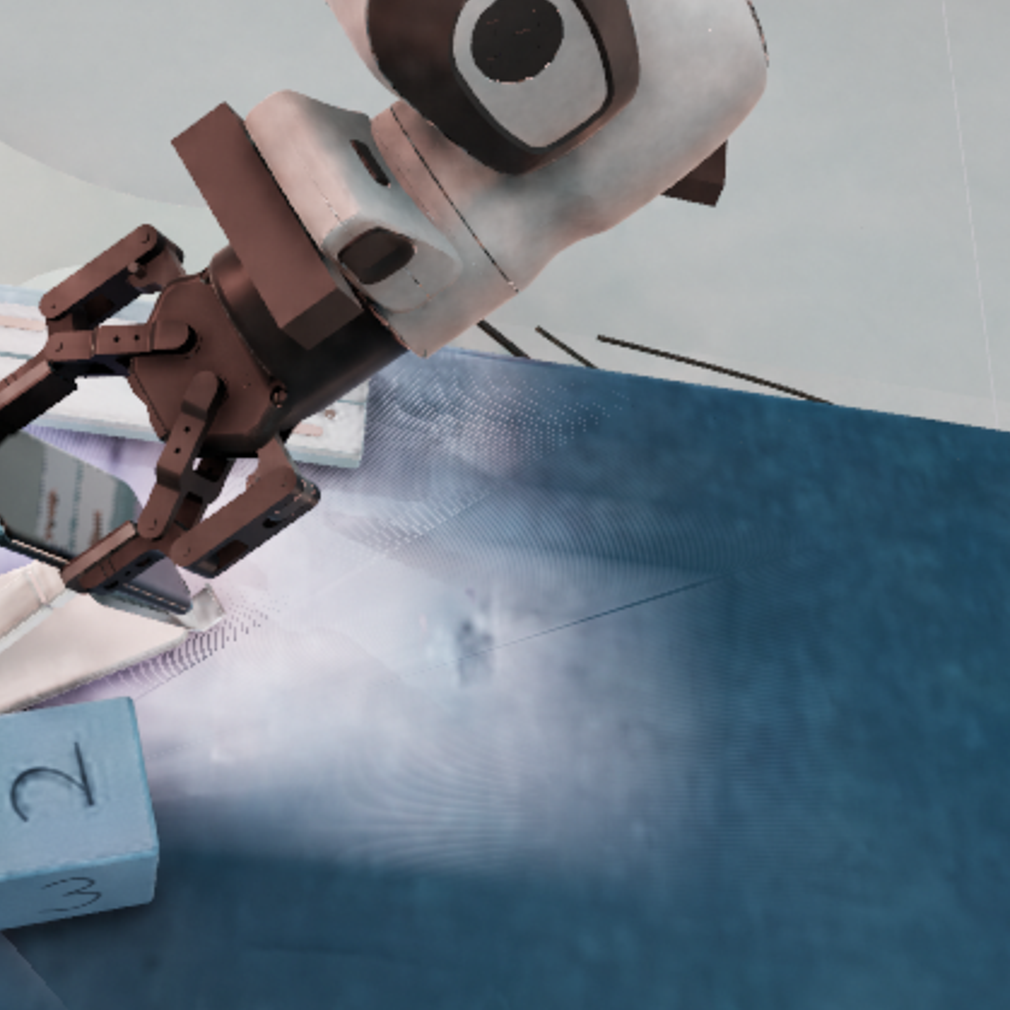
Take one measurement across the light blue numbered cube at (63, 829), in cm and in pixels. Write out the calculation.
Actual size ~ 9.2 cm
Endpoints: (45, 708), (77, 915)
Size in the image = sqrt((77 - 45)**2 + (915 - 708)**2) = 209 px
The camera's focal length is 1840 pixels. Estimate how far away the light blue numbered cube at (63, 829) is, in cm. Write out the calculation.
Depth = focal length * actual size / size in the image = 1840 * 9.2 / 209 = 81.0 cm
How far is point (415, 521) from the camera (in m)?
0.926
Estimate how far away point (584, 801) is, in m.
0.870
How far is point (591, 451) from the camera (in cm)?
96.8
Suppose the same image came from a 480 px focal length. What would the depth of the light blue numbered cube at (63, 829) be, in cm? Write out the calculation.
Depth = focal length * actual size / size in the image = 480 * 9.2 / 209 = 21.1 cm
